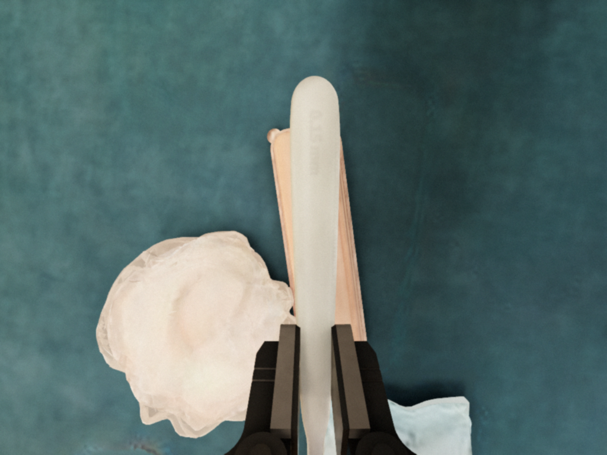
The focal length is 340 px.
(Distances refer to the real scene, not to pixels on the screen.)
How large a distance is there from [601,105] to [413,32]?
0.430 ft

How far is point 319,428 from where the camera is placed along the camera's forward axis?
0.378 feet

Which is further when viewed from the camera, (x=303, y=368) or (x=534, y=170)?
(x=534, y=170)

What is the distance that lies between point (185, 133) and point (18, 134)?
0.470 feet

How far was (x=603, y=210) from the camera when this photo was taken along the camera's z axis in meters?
0.23

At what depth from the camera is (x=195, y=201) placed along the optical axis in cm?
26.5

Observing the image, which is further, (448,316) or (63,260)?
(63,260)

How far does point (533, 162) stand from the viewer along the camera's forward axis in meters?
0.23

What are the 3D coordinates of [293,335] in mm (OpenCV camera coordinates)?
(-3, 34, 109)

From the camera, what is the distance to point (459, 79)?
233mm

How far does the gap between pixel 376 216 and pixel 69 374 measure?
0.949 ft

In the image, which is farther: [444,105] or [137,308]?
[444,105]

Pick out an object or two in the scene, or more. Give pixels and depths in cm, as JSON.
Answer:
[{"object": "pink bath puff", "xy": [189, 351], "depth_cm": 19.4}, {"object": "white toothbrush", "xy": [315, 163], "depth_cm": 10.7}]

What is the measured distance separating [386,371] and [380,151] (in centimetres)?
16.3

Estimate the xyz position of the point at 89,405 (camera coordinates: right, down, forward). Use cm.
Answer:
(-18.3, 15.3, 29.5)

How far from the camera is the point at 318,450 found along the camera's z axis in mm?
117

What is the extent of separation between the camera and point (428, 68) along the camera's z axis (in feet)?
0.77

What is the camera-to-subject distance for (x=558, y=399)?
244 mm
